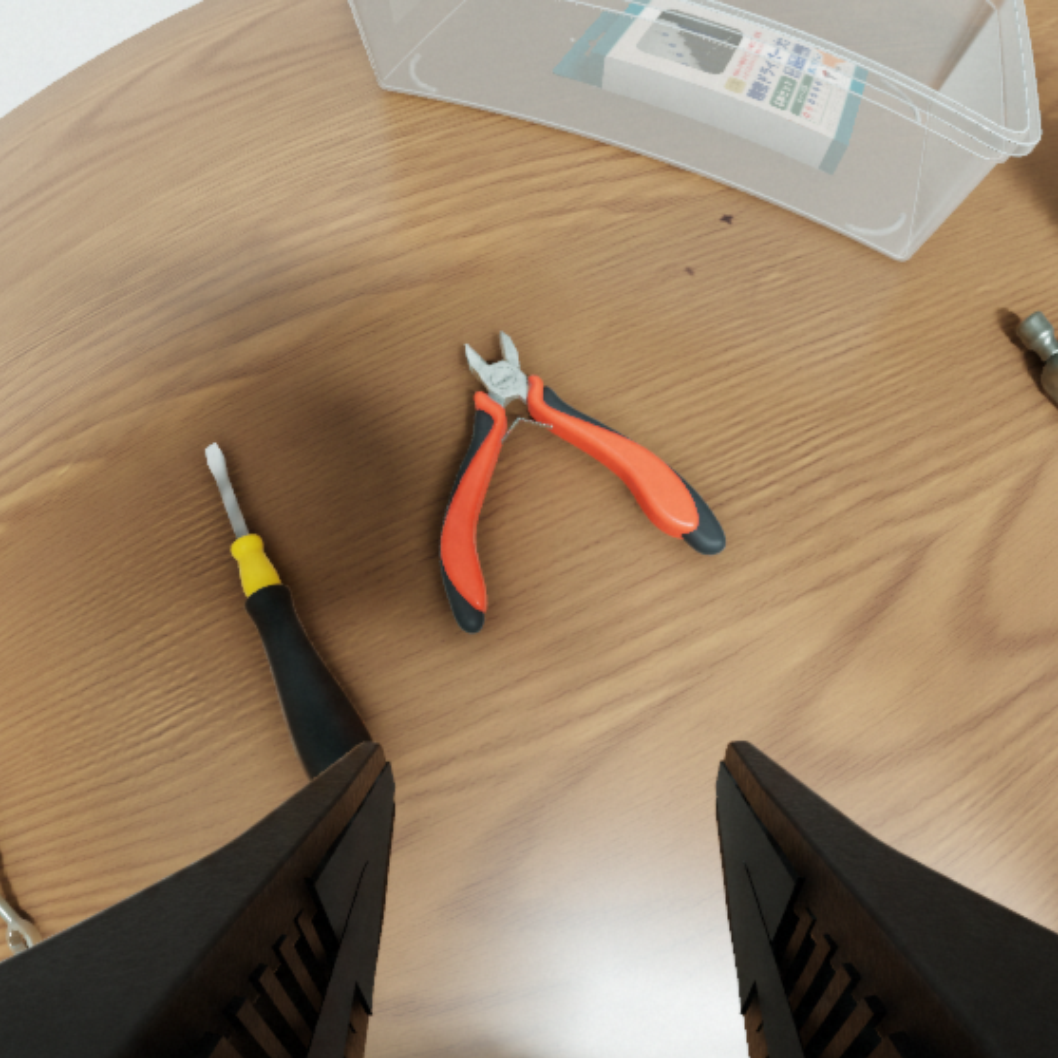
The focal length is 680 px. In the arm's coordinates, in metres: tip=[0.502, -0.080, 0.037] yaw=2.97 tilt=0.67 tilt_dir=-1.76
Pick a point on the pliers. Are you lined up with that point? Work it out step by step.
Pliers: at (642, 475)
Where the gripper would land if lowered straight down: (551, 737)
Error right in the image ≈ 0.031 m
Error up in the image ≈ 0.087 m
Image right, in the arm's axes = (cos(yaw), sin(yaw)) = (cos(2.97), sin(2.97)) = (-0.985, 0.171)
Image up, in the arm's axes = (-sin(yaw), cos(yaw)) = (-0.171, -0.985)
Move = error right × image right + error up × image up = 0.031 × (-0.985, 0.171) + 0.087 × (-0.171, -0.985) = (-0.045, -0.080) m
Target = tip + move = (0.502, -0.080) + (-0.045, -0.080) = (0.457, -0.160) m
Distance to move = √((-0.045)² + (-0.080)²) = 0.092 m
Lined up (within 0.02 m)? 0.092 ≥ 0.02, so no
